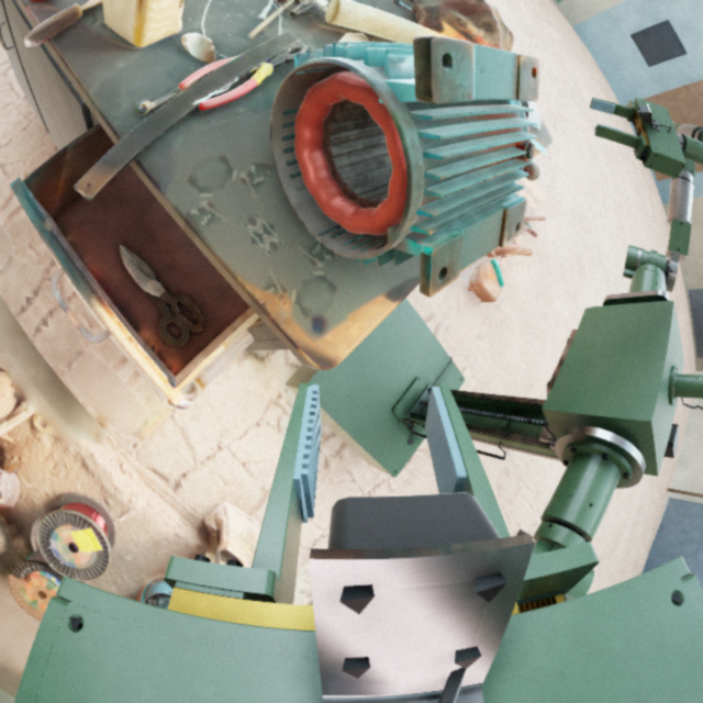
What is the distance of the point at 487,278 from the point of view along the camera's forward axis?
173.2cm

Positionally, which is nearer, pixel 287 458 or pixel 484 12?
pixel 287 458

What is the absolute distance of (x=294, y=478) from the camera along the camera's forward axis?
3.81 inches

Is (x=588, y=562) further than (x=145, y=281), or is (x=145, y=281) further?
(x=145, y=281)

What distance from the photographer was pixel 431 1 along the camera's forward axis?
1.401 feet

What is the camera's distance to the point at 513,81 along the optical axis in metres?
0.216

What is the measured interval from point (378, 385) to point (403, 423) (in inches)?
7.15

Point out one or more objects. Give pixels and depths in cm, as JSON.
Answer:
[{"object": "flat metal bar", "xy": [91, 188], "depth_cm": 25.4}, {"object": "scissors", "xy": [146, 281], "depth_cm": 46.8}, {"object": "teal motor housing", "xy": [454, 133], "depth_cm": 20.1}]

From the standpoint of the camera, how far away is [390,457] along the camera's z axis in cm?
127.4

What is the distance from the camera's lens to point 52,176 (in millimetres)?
312

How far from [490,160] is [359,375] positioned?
1000 millimetres

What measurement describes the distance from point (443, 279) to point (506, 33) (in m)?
0.617

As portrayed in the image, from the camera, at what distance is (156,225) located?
483 millimetres

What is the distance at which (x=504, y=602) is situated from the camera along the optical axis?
0.120 feet

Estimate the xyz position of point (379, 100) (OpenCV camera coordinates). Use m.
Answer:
(0.019, -0.171, 0.202)

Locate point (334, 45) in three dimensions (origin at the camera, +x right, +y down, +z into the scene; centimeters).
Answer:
(-1.3, -22.5, 19.6)

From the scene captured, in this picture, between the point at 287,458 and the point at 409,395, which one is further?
the point at 409,395

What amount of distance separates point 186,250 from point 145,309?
0.111 metres
